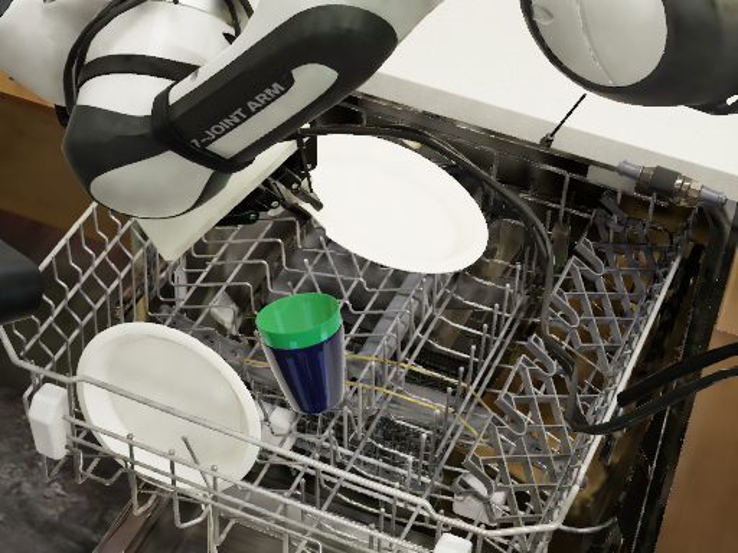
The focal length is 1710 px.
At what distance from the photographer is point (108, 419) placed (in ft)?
5.021

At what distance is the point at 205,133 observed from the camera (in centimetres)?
96.1

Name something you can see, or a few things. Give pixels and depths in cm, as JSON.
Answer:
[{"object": "dishwasher rack", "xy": [372, 388], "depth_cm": 155.2}]

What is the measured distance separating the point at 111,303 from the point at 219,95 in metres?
1.650

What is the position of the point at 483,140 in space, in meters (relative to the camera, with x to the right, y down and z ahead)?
(0.152, -0.181, 2.275)

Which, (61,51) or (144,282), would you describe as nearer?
(61,51)

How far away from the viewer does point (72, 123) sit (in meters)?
1.017

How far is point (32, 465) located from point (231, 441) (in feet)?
2.900

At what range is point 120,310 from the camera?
1.640 m

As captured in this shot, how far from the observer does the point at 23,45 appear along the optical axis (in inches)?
41.61

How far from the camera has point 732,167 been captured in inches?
56.84

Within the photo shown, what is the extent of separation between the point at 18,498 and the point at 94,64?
1347 millimetres

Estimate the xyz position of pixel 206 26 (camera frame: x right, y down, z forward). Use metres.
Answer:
(-0.097, -0.150, 1.026)

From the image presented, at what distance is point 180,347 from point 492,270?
81.7 cm

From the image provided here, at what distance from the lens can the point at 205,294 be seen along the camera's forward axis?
198.4 centimetres

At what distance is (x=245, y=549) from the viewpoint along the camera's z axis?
196.5 cm

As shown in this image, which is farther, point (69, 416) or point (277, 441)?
point (277, 441)
